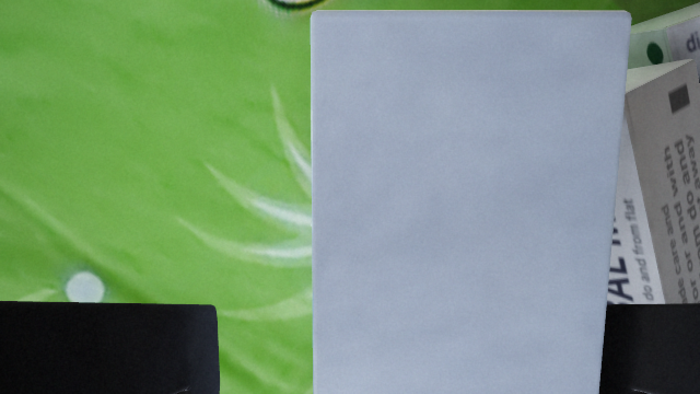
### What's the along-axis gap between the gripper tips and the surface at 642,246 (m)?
about 0.022 m

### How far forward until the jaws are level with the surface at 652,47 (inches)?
about 1.7 in

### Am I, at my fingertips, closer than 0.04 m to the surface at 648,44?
nope

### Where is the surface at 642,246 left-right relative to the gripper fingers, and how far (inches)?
right by 1.8 in

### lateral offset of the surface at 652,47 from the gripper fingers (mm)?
right by 54 mm

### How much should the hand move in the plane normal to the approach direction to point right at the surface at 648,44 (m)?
right by 0.054 m, up by 0.045 m

